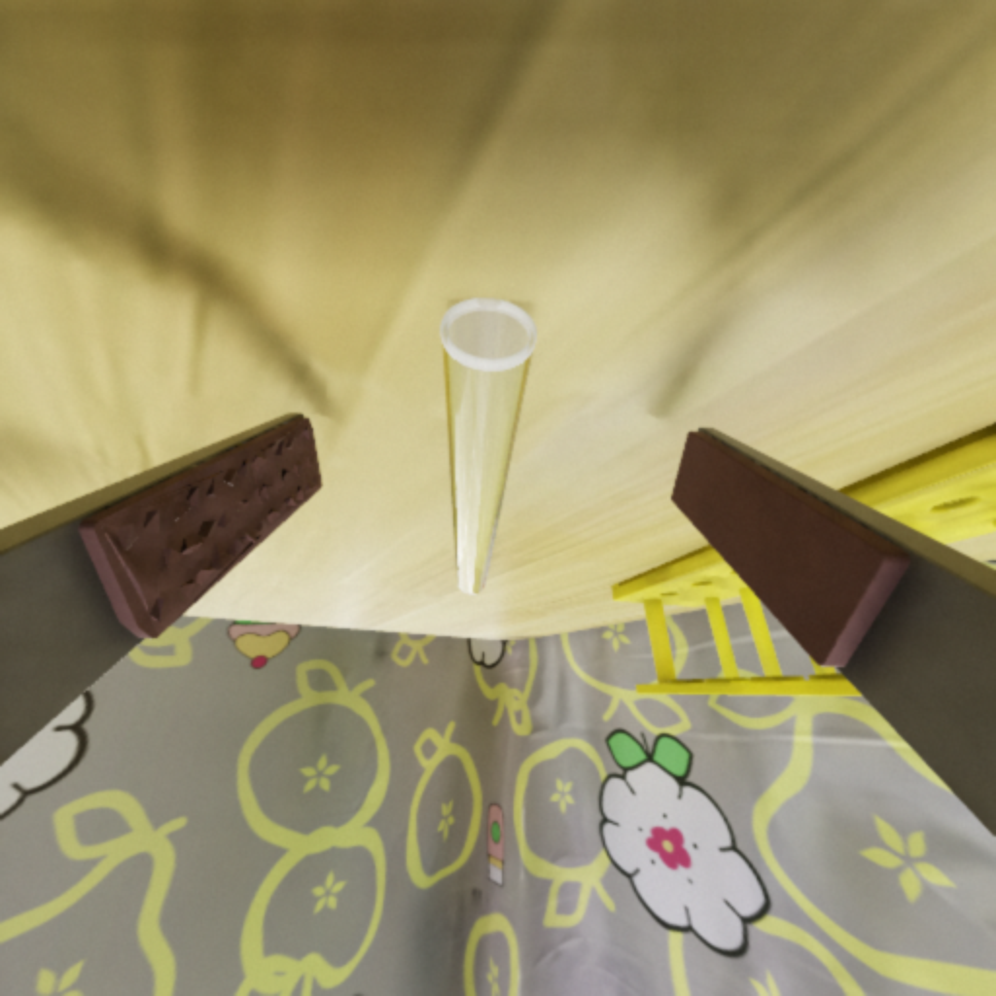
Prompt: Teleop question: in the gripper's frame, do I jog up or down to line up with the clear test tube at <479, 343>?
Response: Up

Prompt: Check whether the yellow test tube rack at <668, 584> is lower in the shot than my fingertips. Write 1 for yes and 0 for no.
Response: 1

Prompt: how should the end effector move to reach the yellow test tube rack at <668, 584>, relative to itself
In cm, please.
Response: Right: 11.2 centimetres; down: 12.9 centimetres; forward: 11.1 centimetres

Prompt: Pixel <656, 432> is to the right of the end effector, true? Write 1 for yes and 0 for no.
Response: 1

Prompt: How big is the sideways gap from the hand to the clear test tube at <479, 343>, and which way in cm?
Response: Left: 0.5 centimetres

